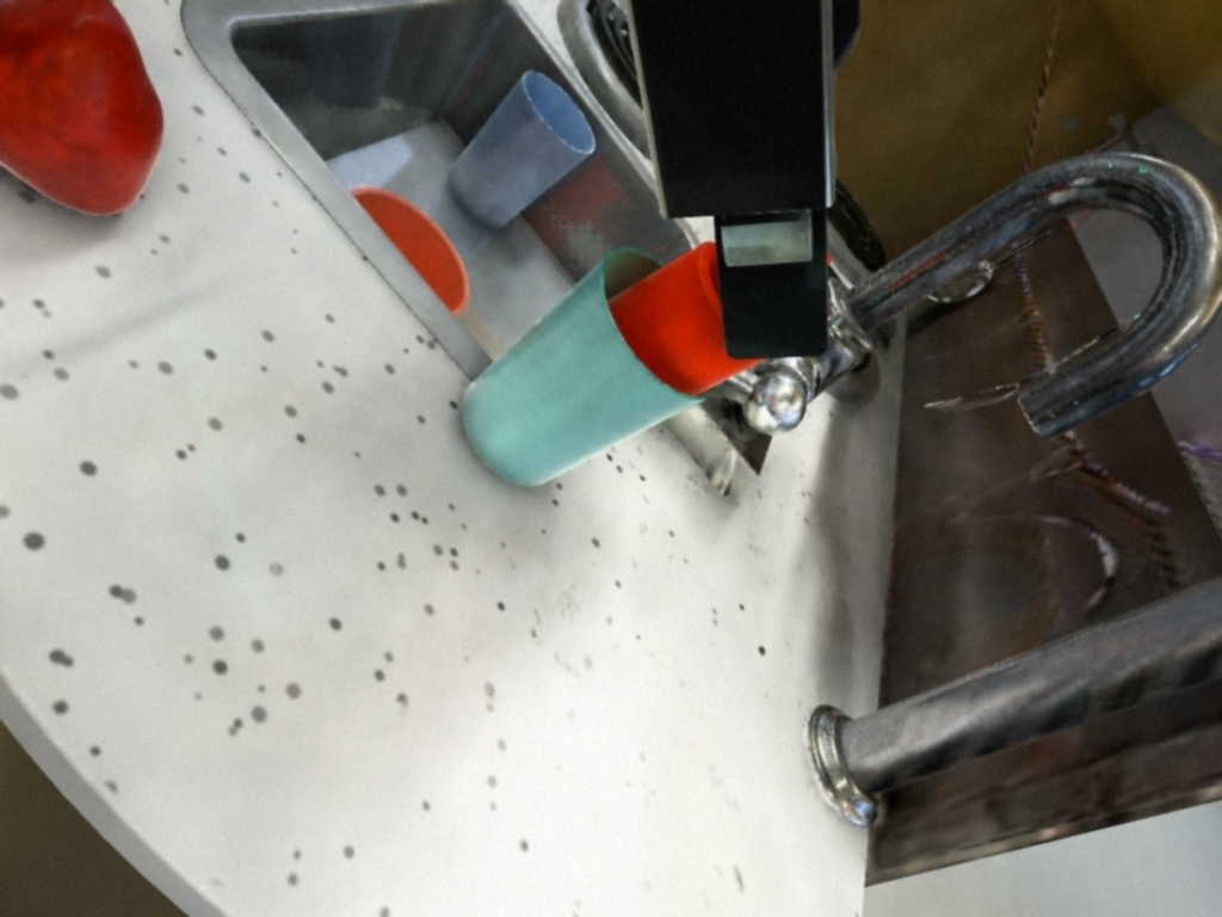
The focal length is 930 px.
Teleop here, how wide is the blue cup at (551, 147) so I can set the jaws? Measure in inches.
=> 1.7 inches
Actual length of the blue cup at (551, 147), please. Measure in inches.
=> 3.0 inches
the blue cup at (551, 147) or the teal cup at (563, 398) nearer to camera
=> the teal cup
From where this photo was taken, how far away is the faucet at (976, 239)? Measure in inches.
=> 13.3 inches
